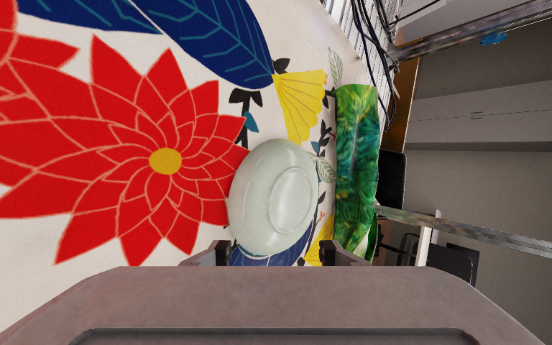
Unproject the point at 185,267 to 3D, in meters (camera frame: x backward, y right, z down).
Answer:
(-0.104, -0.052, 0.054)

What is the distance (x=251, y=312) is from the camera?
0.246ft

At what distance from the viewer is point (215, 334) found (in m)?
0.07

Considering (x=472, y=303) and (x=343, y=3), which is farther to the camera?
(x=343, y=3)

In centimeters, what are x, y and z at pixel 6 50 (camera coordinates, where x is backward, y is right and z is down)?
(-11.8, -17.6, -8.0)

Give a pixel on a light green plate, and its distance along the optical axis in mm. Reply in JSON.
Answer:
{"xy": [284, 213], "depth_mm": 275}

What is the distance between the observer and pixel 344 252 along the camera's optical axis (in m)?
0.13

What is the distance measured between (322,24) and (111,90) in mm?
326

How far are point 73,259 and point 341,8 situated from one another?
22.17 inches

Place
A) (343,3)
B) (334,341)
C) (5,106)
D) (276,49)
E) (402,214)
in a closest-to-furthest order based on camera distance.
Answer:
(334,341)
(5,106)
(276,49)
(343,3)
(402,214)

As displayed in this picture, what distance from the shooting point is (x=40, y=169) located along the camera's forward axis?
0.13m

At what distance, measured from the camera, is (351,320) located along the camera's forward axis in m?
0.07

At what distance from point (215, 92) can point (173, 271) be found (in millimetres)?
190

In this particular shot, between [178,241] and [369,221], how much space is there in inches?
14.79

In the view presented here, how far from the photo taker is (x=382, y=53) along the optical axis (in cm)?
49.4

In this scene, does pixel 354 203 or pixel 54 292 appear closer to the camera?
pixel 54 292

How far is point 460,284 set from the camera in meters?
0.09

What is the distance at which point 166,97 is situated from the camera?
181 mm
